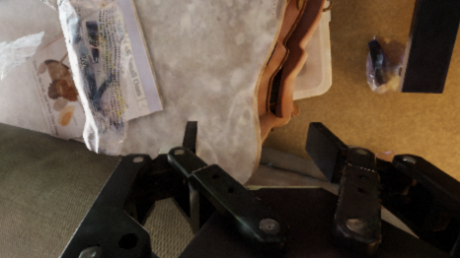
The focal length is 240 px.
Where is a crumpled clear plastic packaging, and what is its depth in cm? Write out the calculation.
Position in the image: (107, 79)
Edge pixels: (71, 75), (129, 63)
Size in the image = sqrt((129 - 71)^2 + (75 - 63)^2) = 59 px
True size ≈ 7.9 cm
Distance from the camera = focal length * true size / size in the image = 240 * 7.9 / 59 = 32.1 cm
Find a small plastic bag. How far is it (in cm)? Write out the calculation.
Position in the image: (378, 72)
Edge pixels: (378, 93), (388, 38)
Size in the image = sqrt((388 - 378)^2 + (93 - 38)^2) = 56 px
True size ≈ 14.1 cm
Distance from the camera = focal length * true size / size in the image = 240 * 14.1 / 56 = 60.4 cm
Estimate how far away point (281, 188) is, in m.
0.096
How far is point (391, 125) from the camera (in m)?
0.670
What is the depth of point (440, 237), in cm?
9.5
